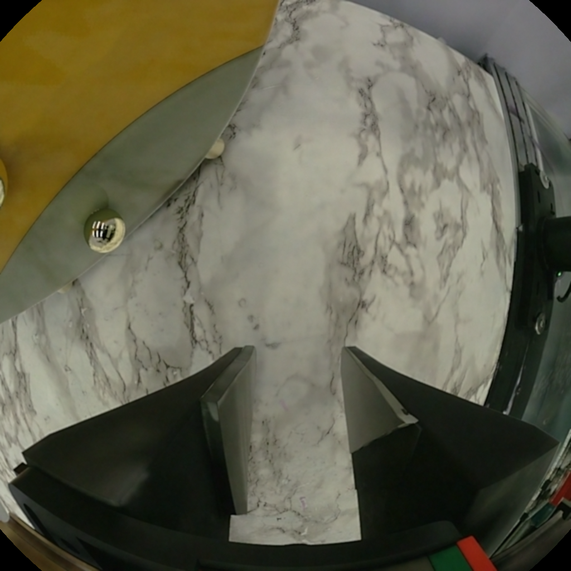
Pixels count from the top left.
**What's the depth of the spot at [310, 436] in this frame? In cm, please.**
18.4cm.

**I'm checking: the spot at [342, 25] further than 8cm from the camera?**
Yes.

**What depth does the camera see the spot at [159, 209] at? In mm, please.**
162mm.

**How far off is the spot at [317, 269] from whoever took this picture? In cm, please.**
17.8cm.

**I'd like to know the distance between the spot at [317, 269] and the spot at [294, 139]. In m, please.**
0.099m.

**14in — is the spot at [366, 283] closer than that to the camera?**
Yes.

